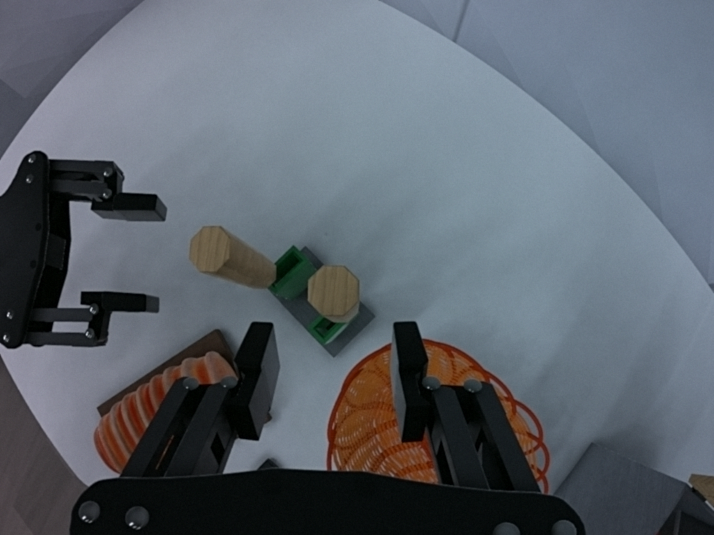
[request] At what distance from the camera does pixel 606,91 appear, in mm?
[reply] Around 233mm.
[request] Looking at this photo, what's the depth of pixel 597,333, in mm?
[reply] 266mm.
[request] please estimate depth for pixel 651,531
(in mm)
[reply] It's roughly 127mm from the lens.
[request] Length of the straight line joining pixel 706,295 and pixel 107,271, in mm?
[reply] approx 619mm
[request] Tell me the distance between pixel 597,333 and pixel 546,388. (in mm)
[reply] Around 69mm.
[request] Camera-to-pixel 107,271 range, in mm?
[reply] About 280mm from the camera.
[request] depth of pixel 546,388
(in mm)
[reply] Around 259mm.
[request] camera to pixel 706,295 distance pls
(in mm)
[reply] I'd say 268mm.
